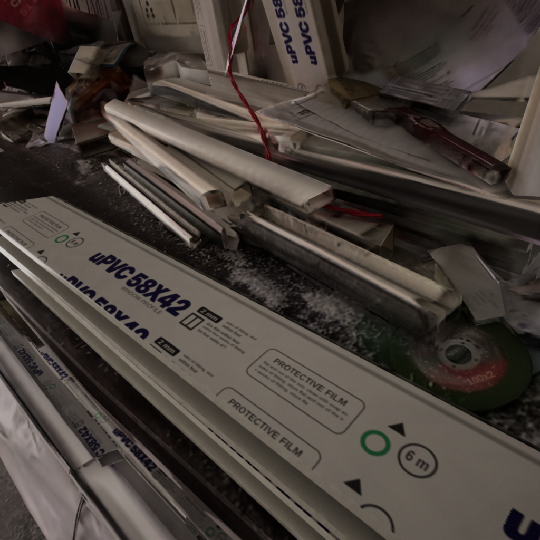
As for the spot at pixel [259, 114] and the offcut at [295, 190], the farther away is the spot at pixel [259, 114].
Measured from the camera, the spot at pixel [394, 362] is 29.7 cm away.
The estimated depth of the paper at [403, 150] from the camera is 36.8 cm.
Between the green cutting disc at [496, 360] and the spot at pixel [11, 403], the greater distance from the camera belongs to the spot at pixel [11, 403].
From the viewpoint of this photo, the spot at pixel [290, 506] is 20.0 cm away.
Of the spot at pixel [160, 348] and the spot at pixel [434, 184], the one farther from the camera is the spot at pixel [434, 184].
The 3D distance between the offcut at [295, 190] and the paper at [403, 150] comes to 9.5 cm.
